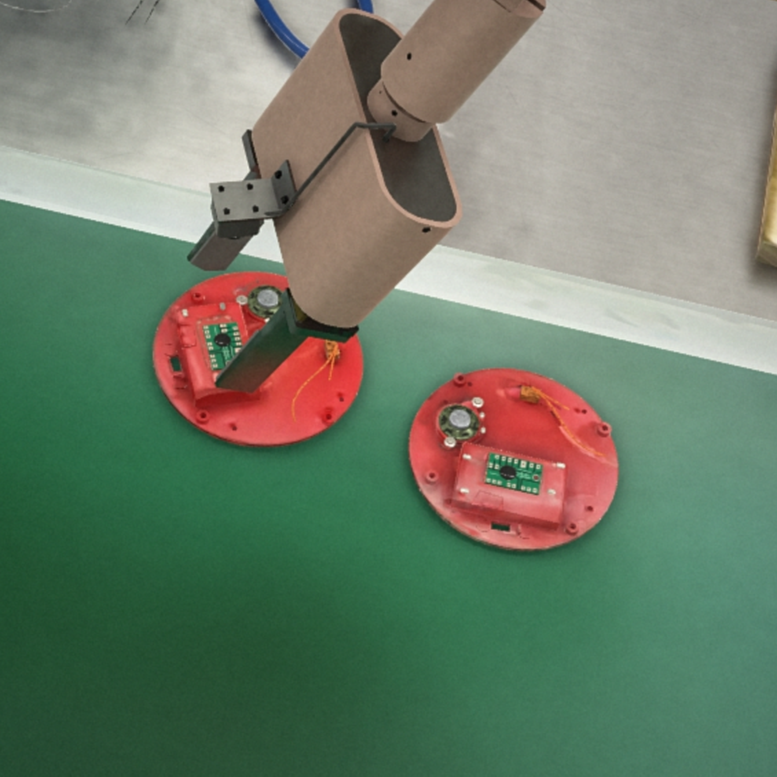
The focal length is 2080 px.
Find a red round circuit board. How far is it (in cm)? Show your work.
Location: (543, 476)
Opposite edges: (418, 412), (608, 507)
Apparent size = √((608 − 418)² + (507 − 412)²) = 212 px
Physical size ≈ 12.7 cm
Distance = focal length × physical size ÷ apparent size = 2080 × 12.7 ÷ 212 = 124.6 cm
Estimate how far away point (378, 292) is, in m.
1.11
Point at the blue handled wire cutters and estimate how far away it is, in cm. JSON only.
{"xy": [279, 26], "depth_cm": 140.1}
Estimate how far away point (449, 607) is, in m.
1.18
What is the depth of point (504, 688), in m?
1.16
